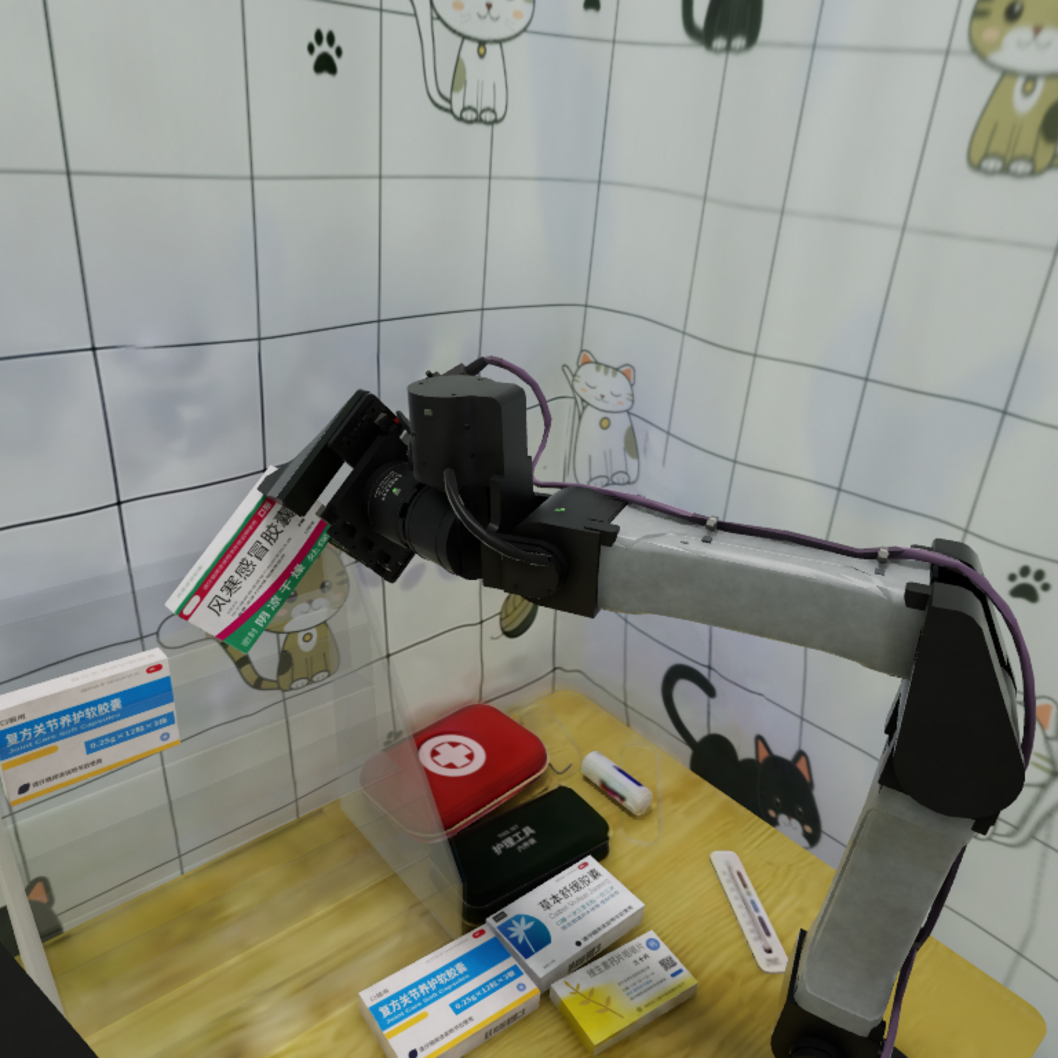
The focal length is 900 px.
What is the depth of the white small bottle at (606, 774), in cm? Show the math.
Actual span ≈ 8.8 cm
Opposite edges: (584, 757), (648, 807)
Span in pixels = √((648 − 584)² + (807 − 757)²) = 81 px
Depth = focal length × actual span ÷ span in pixels = 900 × 8.8 ÷ 81 = 97.8 cm
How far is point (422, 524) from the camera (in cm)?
58.7
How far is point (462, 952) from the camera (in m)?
0.77
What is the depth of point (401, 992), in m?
0.73
